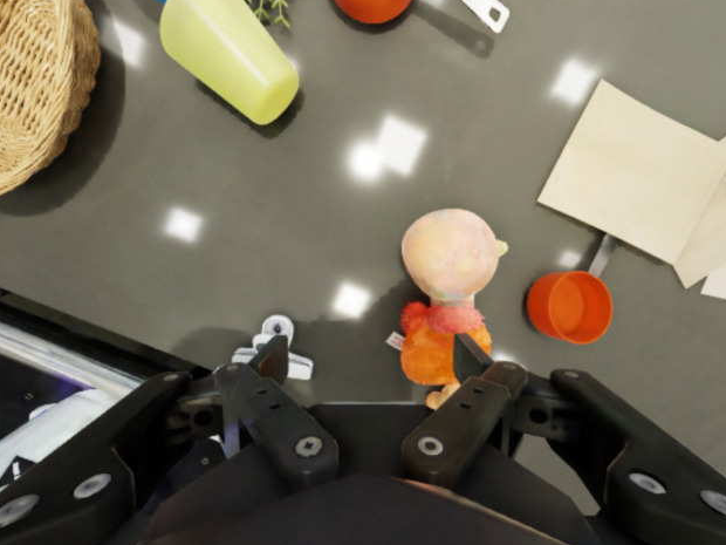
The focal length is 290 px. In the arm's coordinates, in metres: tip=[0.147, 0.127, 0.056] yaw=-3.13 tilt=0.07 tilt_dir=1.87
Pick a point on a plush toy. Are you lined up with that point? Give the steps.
Plush toy: at (456, 260)
Spot straight below the gripper: (369, 281)
Gap right in the picture ≈ 0.071 m
Gap up in the picture ≈ 0.035 m
Picture right, in the arm's axes = (cos(yaw), sin(yaw)) = (cos(-3.13), sin(-3.13)) = (-1.000, -0.012)
Picture up, in the arm's axes = (-sin(yaw), cos(yaw)) = (0.012, -1.000)
Move = gap right · picture right + gap up · picture up = 0.071 · (-1.000, -0.012) + 0.035 · (0.012, -1.000) = (-0.071, -0.036) m
Target = tip + move = (0.147, 0.127) + (-0.071, -0.036) = (0.076, 0.091) m
Length of the move = √((-0.071)² + (-0.036)²) = 0.080 m
Lined up (within 0.02 m)? 0.080 ≥ 0.02, so no
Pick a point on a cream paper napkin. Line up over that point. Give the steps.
Cream paper napkin: at (613, 143)
Spot straight below the gripper: (369, 281)
Gap right in the picture ≈ 0.247 m
Gap up in the picture ≈ 0.144 m
Picture right, in the arm's axes = (cos(yaw), sin(yaw)) = (cos(-3.13), sin(-3.13)) = (-1.000, -0.012)
Picture up, in the arm's axes = (-sin(yaw), cos(yaw)) = (0.012, -1.000)
Move = gap right · picture right + gap up · picture up = 0.247 · (-1.000, -0.012) + 0.144 · (0.012, -1.000) = (-0.245, -0.147) m
Target = tip + move = (0.147, 0.127) + (-0.245, -0.147) = (-0.098, -0.020) m
Length of the move = √((-0.245)² + (-0.147)²) = 0.286 m
Lined up before the move (within 0.02 m)? 0.286 ≥ 0.02, so no
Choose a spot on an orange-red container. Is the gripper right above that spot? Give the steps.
Orange-red container: at (589, 310)
Spot straight below the gripper: (369, 281)
Gap right in the picture ≈ 0.238 m
Gap up in the picture ≈ -0.028 m
Picture right, in the arm's axes = (cos(yaw), sin(yaw)) = (cos(-3.13), sin(-3.13)) = (-1.000, -0.012)
Picture up, in the arm's axes = (-sin(yaw), cos(yaw)) = (0.012, -1.000)
Move = gap right · picture right + gap up · picture up = 0.238 · (-1.000, -0.012) + (-0.028) · (0.012, -1.000) = (-0.238, 0.025) m
Target = tip + move = (0.147, 0.127) + (-0.238, 0.025) = (-0.091, 0.152) m
Length of the move = √((-0.238)² + 0.025²) = 0.239 m
Lined up (within 0.02 m)? 0.239 ≥ 0.02, so no
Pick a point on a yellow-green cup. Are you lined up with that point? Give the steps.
Yellow-green cup: at (214, 42)
Spot straight below the gripper: (369, 281)
Gap right in the picture ≈ -0.115 m
Gap up in the picture ≈ 0.196 m
Picture right, in the arm's axes = (cos(yaw), sin(yaw)) = (cos(-3.13), sin(-3.13)) = (-1.000, -0.012)
Picture up, in the arm's axes = (-sin(yaw), cos(yaw)) = (0.012, -1.000)
Move = gap right · picture right + gap up · picture up = -0.115 · (-1.000, -0.012) + 0.196 · (0.012, -1.000) = (0.117, -0.195) m
Target = tip + move = (0.147, 0.127) + (0.117, -0.195) = (0.264, -0.068) m
Length of the move = √(0.117² + (-0.195)²) = 0.227 m
Lined up (within 0.02 m)? 0.227 ≥ 0.02, so no
